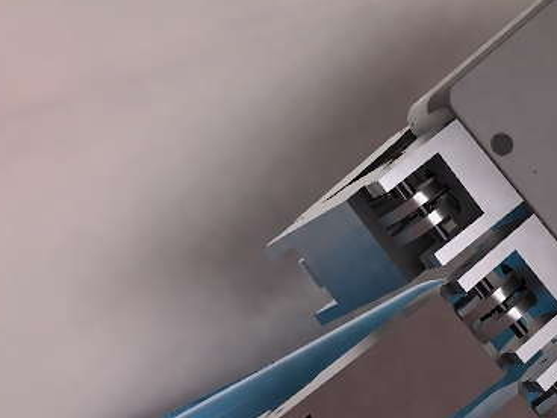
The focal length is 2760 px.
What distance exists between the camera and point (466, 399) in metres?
0.637

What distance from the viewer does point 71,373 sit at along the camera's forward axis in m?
0.803

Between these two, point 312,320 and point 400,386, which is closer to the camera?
point 400,386

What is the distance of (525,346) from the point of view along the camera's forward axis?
632 millimetres

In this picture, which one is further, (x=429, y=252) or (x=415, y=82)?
(x=415, y=82)

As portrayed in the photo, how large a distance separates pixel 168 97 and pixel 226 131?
20 mm

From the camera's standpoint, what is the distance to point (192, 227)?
2.684 ft

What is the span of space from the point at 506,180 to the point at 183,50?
0.212 meters

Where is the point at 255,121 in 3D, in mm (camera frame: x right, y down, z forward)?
(-7, -26, 828)

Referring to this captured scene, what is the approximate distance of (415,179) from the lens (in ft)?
2.307

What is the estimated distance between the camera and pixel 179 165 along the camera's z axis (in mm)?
821

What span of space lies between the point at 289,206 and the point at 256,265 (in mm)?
21

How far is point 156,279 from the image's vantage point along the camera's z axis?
813mm

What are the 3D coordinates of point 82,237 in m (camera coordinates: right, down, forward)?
(-0.058, 0.008, 0.811)

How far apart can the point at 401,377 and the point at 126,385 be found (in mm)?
184

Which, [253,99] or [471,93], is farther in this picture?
[253,99]

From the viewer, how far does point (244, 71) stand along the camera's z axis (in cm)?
83.0

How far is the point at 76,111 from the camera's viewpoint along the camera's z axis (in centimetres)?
81.7

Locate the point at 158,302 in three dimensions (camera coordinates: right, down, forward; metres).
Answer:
(-0.035, 0.027, 0.812)

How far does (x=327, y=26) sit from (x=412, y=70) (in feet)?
0.096

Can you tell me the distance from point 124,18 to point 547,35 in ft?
0.703
